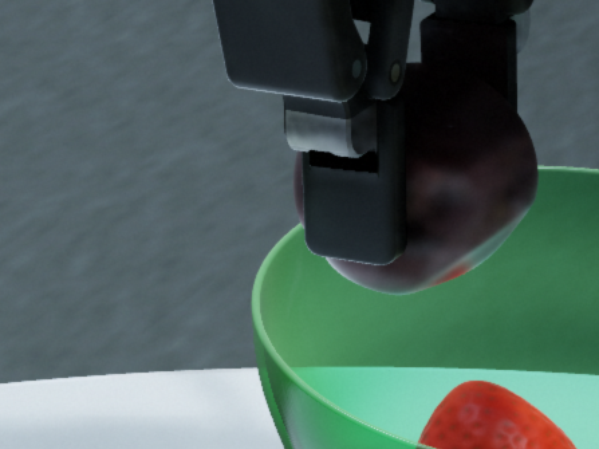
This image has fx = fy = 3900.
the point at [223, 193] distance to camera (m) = 2.77
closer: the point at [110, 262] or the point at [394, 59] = point at [394, 59]
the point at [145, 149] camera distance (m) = 2.83
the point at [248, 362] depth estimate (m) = 2.56
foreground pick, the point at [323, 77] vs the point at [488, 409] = point at [323, 77]
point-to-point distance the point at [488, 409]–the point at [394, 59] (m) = 0.16
